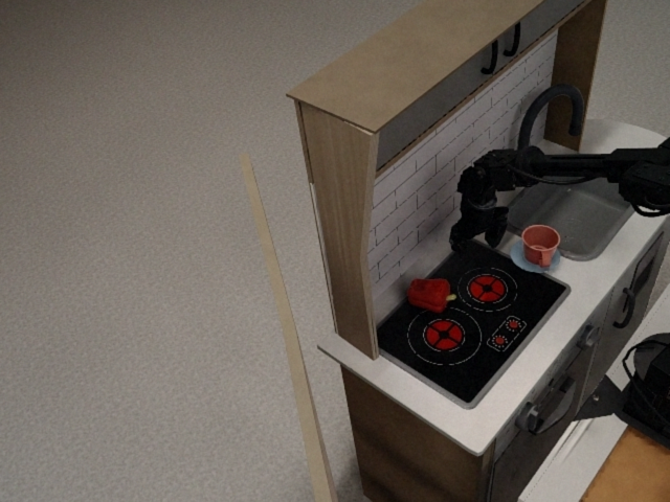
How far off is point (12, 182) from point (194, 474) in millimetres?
1394

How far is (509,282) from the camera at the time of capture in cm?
105.7

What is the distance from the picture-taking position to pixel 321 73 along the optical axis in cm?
75.2

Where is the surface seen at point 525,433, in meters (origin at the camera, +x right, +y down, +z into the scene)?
(0.287, 0.276, 1.014)

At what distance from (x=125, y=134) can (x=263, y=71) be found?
0.605 metres

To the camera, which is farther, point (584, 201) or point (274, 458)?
point (274, 458)

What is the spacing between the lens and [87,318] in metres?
1.866

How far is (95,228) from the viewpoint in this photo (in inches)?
83.92

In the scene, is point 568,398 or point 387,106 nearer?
point 387,106

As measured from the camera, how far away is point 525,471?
1.146 meters

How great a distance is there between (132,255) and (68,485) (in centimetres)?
72.5

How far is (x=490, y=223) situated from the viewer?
101.4 centimetres

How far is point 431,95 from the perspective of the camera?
822 millimetres

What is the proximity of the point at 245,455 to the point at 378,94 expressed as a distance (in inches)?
41.53

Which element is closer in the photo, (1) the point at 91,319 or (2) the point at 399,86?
(2) the point at 399,86

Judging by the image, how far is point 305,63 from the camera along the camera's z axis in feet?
8.881

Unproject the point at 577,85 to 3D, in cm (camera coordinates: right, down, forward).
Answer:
(42.7, -29.2, 118.3)
